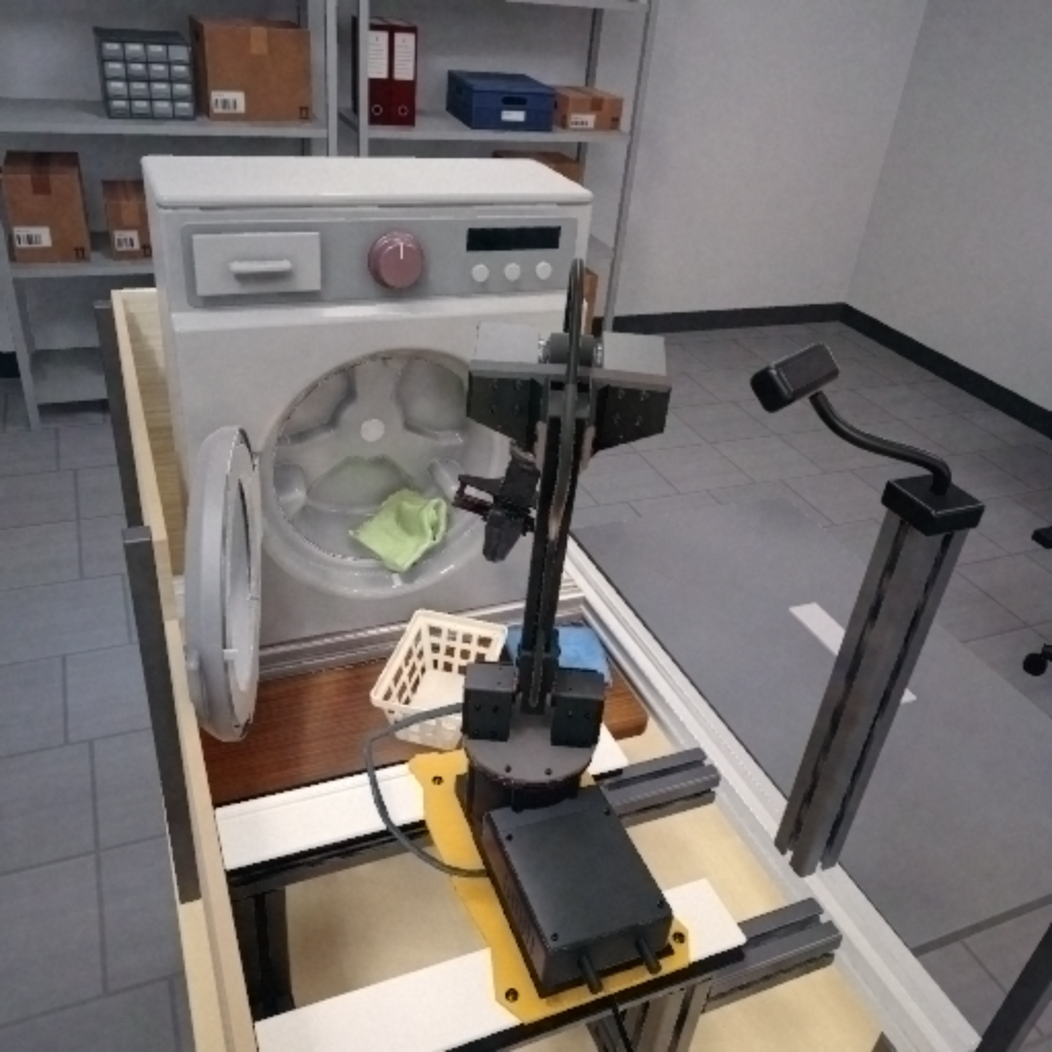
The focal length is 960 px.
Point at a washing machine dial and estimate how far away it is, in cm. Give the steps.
Pixel: (399, 251)
Edges: (395, 232), (395, 289)
Span in the image = 289 − 232 = 57 px
Physical span ≈ 4.7 cm
Depth = focal length × physical span / span in the image = 960 × 4.7 / 57 = 79.2 cm
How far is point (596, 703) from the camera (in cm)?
65.4
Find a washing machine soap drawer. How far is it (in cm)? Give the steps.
Pixel: (224, 257)
Edges: (195, 265), (320, 261)
Span in the image = √((320 − 195)² + (265 − 261)²) = 125 px
Physical span ≈ 9.9 cm
Depth = focal length × physical span / span in the image = 960 × 9.9 / 125 = 76.0 cm
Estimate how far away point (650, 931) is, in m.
0.606
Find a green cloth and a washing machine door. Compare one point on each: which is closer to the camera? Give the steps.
Green cloth: pixel (383, 537), depth ≈ 101.4 cm
Washing machine door: pixel (224, 627), depth ≈ 65.8 cm
Comparison: 65.8 < 101.4
Closer: washing machine door
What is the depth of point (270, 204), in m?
0.761
